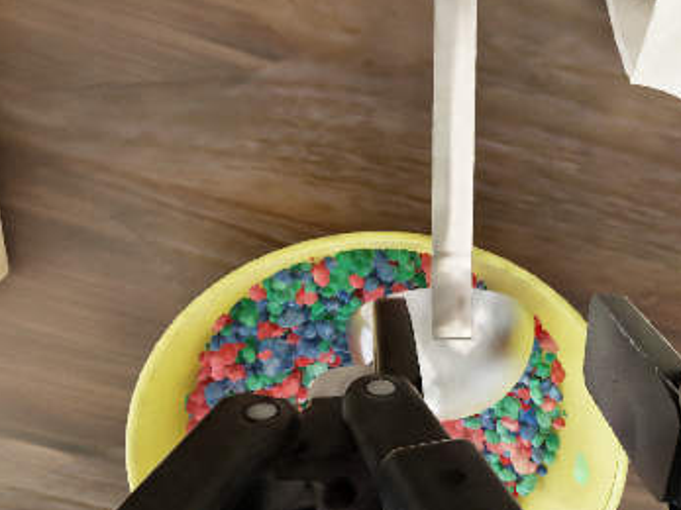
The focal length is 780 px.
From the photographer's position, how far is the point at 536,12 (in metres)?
0.283

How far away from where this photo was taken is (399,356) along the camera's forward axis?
136 millimetres

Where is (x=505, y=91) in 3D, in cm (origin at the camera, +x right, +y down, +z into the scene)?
(6.2, -6.1, 29.3)

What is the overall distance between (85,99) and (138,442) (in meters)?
0.129

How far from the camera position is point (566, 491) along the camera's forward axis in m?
0.298

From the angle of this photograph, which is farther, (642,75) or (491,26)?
(491,26)

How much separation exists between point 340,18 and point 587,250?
13.4cm

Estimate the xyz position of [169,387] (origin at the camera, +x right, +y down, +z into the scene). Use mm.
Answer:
(-61, 48, 280)

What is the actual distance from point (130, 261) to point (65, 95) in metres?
0.069

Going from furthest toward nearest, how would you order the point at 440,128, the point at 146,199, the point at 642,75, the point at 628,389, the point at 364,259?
the point at 146,199
the point at 364,259
the point at 440,128
the point at 642,75
the point at 628,389

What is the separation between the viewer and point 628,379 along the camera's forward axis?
142 mm

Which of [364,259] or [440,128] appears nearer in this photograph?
[440,128]

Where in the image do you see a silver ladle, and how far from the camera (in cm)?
[460, 338], 23.7 cm

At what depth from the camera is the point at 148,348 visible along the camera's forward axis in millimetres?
332

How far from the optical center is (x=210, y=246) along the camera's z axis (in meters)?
0.315

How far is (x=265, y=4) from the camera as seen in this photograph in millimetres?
283

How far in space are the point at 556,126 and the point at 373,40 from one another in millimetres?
77

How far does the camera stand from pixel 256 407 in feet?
0.379
